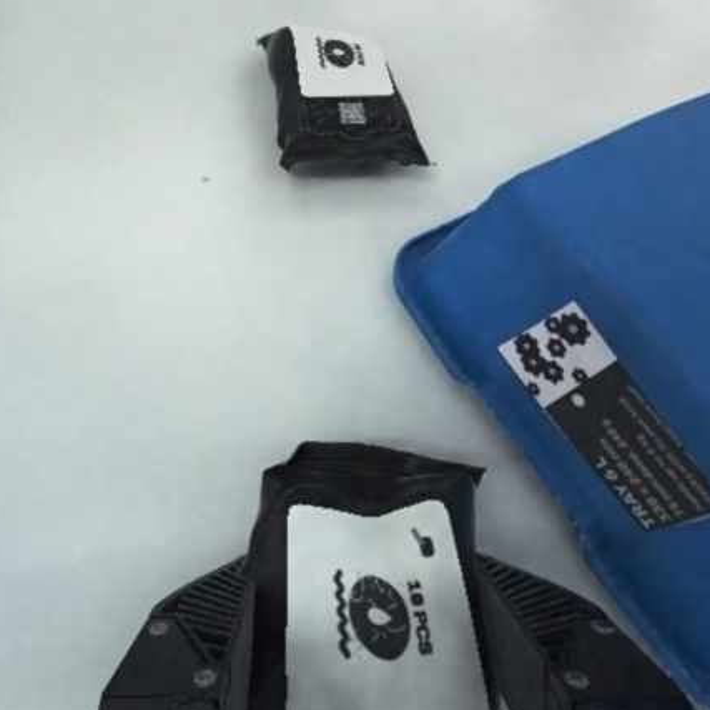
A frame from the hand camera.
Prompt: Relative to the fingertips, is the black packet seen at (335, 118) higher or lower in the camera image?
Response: higher

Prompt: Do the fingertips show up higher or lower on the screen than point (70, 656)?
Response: higher

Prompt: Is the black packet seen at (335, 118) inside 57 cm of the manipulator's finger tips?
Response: yep

